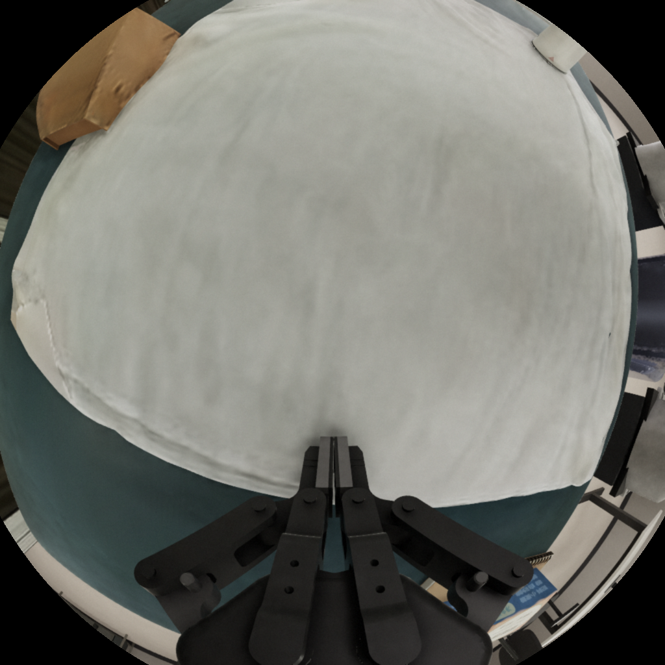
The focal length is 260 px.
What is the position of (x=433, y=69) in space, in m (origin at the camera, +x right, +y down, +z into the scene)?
(0.082, -0.214, 0.123)

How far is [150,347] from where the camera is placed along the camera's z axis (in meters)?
0.12

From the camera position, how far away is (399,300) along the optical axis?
5.12 inches

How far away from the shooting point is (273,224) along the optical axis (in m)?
0.12

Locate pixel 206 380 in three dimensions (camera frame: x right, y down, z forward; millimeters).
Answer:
(-66, 25, 124)

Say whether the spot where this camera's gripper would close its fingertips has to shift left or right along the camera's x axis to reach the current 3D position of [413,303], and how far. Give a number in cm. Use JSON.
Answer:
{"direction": "right", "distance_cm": 4.1}

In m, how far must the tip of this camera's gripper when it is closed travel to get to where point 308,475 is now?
0.02

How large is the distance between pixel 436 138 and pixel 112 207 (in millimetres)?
214

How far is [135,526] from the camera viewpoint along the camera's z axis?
12.6cm

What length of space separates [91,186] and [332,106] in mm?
177

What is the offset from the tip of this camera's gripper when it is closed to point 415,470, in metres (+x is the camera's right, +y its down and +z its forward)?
(0.049, 0.019, 0.015)

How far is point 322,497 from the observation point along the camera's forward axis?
0.08 metres

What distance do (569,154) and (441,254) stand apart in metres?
0.22

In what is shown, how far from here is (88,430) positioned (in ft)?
0.39

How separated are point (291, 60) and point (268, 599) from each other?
276mm

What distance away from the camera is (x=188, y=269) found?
0.396 feet

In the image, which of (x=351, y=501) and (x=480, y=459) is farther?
(x=480, y=459)

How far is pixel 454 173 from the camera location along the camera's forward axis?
12.8 centimetres

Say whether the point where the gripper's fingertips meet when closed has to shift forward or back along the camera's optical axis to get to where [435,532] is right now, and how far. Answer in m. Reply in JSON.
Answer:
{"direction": "back", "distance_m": 0.057}

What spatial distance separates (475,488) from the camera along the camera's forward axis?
0.14 metres

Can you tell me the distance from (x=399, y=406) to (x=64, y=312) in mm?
228

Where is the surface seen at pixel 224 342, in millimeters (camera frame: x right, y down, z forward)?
(-54, 5, 124)

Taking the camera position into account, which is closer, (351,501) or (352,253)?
(351,501)

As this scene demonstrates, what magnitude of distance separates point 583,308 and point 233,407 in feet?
0.86

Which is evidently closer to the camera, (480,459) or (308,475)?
(308,475)
